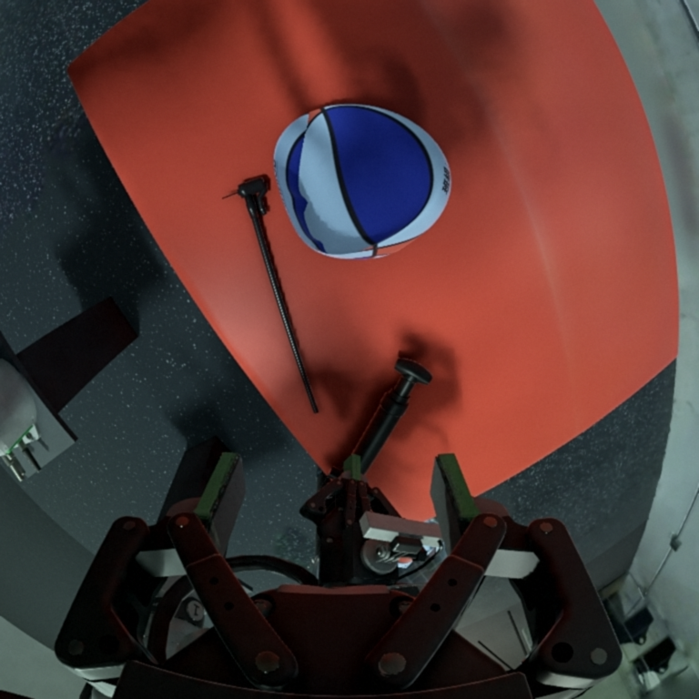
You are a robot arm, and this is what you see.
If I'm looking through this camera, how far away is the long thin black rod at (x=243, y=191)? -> I'd estimate 32.2 cm.
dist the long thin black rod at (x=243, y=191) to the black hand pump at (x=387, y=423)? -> Close to 32.1 cm.
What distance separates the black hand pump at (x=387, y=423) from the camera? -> About 43.2 cm from the camera.
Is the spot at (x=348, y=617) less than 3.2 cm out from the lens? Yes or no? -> no
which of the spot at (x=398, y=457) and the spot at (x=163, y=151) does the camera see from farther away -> That's the spot at (x=398, y=457).
